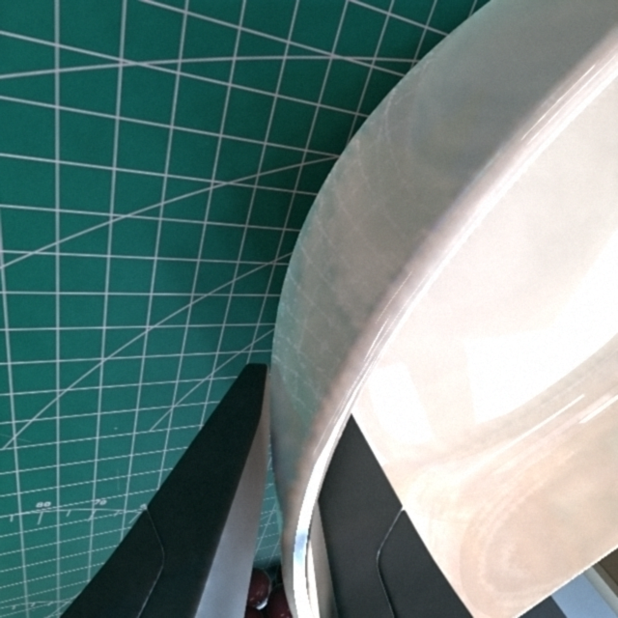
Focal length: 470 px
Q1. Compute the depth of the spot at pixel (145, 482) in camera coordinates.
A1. about 156 mm

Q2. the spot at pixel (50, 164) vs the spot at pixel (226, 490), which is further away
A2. the spot at pixel (50, 164)

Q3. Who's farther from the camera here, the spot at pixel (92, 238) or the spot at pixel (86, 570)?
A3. the spot at pixel (86, 570)

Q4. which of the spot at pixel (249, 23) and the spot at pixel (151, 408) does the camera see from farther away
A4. the spot at pixel (151, 408)

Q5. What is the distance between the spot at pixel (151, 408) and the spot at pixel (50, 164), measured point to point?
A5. about 74 mm

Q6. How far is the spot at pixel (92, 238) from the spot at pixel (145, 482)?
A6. about 91 mm

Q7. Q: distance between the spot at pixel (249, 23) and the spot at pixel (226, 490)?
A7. about 81 mm

